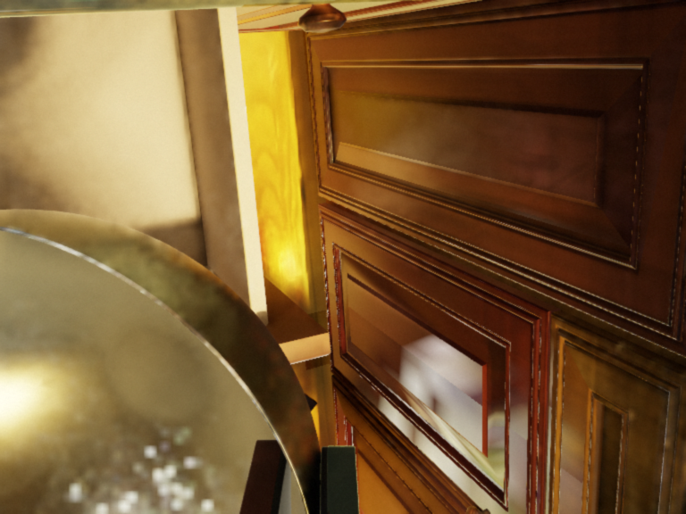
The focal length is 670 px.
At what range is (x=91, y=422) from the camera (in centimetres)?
19.2

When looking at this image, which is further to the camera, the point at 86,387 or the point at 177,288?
the point at 86,387

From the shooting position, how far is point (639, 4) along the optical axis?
49.2 cm

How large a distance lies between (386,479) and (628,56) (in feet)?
2.63

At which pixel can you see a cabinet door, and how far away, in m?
[481, 367], 0.774 m

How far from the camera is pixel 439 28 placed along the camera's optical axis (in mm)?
732

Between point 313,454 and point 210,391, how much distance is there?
0.06 meters

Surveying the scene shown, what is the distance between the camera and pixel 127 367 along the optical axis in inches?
7.40

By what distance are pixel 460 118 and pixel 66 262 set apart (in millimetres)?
613

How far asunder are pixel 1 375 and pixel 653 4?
48.5cm

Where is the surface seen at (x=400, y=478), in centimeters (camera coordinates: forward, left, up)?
(104.3, -8.9, -34.4)

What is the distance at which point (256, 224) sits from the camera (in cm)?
36.7

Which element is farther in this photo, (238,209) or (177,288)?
(238,209)

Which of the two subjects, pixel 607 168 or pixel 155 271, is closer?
pixel 155 271

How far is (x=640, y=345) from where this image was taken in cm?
56.7

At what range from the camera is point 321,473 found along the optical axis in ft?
0.41

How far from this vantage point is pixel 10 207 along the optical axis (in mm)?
409

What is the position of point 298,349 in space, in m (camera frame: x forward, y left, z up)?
(0.365, 0.024, -0.050)
